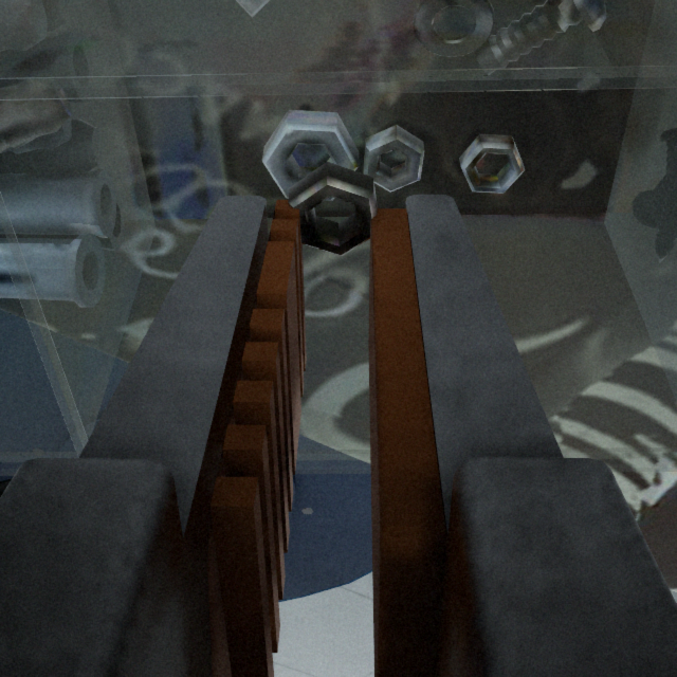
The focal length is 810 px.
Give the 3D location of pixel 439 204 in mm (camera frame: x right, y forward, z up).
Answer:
(8, 68, 11)

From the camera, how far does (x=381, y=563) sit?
38 mm

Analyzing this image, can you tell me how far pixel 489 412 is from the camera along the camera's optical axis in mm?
44

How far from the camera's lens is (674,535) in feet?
0.52

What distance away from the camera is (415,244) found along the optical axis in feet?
0.20

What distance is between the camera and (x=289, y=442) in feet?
0.19

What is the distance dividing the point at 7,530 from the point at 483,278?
0.04 meters

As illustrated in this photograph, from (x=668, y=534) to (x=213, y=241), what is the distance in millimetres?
131

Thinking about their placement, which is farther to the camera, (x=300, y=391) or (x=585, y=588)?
(x=300, y=391)

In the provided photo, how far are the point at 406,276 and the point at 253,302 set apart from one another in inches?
0.46

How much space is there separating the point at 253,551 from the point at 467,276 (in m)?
0.03

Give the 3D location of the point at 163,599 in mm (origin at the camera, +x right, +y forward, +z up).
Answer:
(-7, 33, -10)

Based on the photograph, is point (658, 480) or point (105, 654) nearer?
point (105, 654)

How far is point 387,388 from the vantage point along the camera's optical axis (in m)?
0.05

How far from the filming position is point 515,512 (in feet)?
0.10

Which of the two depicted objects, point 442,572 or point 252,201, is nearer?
point 442,572

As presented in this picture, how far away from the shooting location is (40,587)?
2.8cm

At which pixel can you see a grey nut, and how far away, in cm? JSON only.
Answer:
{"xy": [336, 188], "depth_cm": 6.5}
